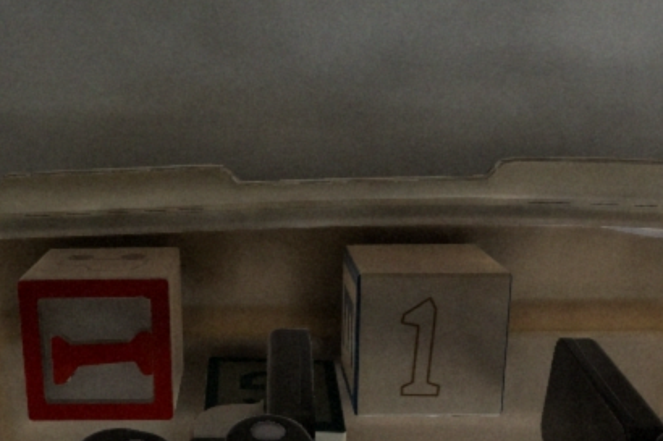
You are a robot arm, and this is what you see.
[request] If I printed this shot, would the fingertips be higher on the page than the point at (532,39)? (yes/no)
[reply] No
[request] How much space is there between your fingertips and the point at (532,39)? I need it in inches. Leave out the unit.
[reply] 2.9
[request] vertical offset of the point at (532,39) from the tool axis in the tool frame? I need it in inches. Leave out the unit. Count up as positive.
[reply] 2.3
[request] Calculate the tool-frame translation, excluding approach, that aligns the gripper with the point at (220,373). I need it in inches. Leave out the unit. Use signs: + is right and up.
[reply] [-1.6, -0.5]
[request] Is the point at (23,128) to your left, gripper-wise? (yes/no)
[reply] Yes
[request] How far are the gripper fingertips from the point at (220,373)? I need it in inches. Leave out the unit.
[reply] 2.0
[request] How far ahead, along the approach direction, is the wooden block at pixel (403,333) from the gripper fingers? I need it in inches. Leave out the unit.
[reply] 0.3
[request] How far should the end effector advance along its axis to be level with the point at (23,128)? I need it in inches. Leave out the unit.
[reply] 1.5
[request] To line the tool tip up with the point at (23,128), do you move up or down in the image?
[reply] up
